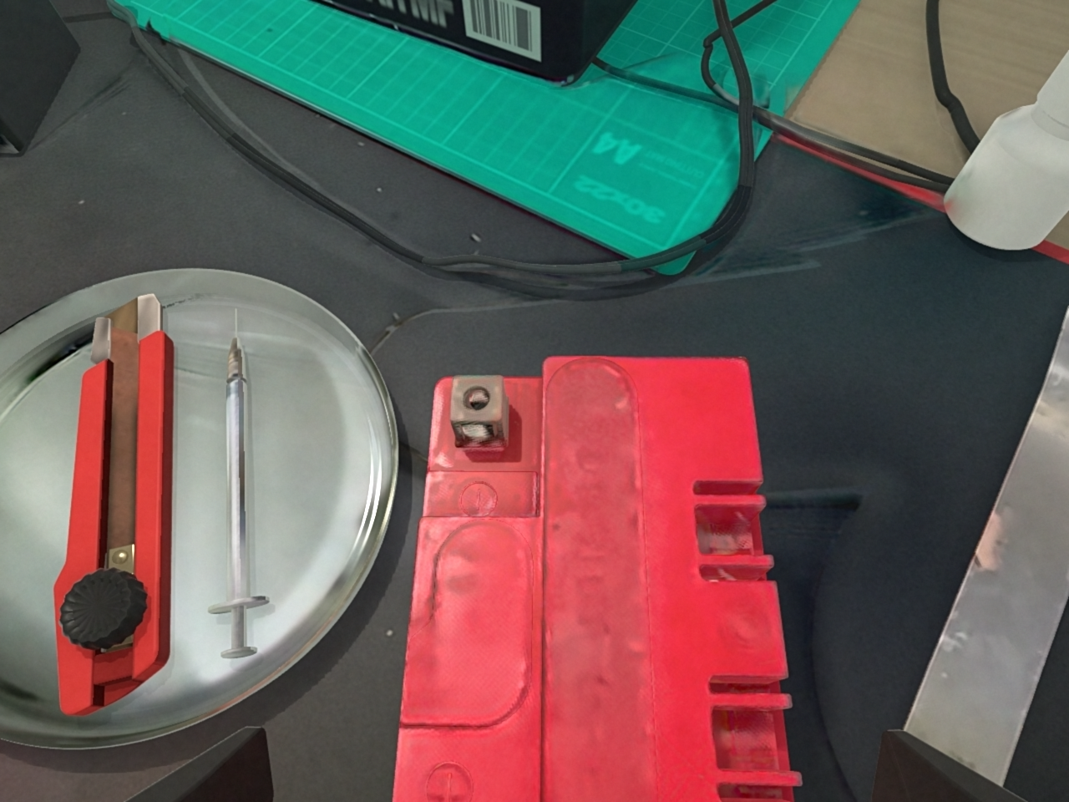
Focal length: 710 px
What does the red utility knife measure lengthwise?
13.2 cm
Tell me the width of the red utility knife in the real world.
2.9 cm
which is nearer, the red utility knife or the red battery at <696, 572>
the red battery
